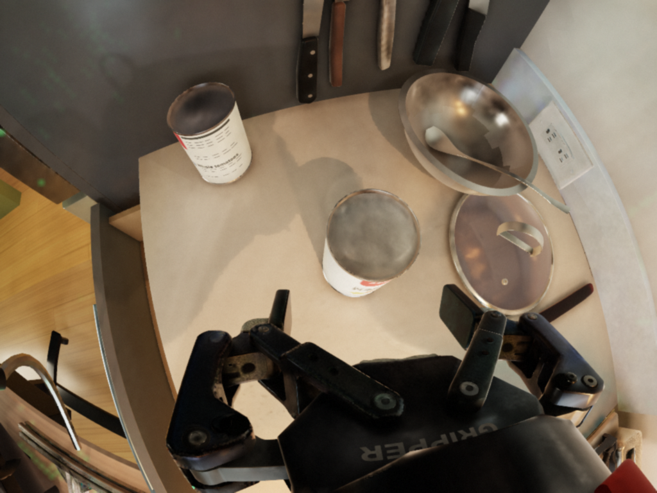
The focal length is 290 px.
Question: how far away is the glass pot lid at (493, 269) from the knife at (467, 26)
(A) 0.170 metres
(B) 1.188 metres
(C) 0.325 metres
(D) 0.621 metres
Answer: (C) 0.325 metres

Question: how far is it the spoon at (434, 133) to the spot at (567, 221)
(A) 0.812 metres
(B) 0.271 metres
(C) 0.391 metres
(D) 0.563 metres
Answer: (B) 0.271 metres

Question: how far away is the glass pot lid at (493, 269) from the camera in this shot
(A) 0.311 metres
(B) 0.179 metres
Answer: (A) 0.311 metres

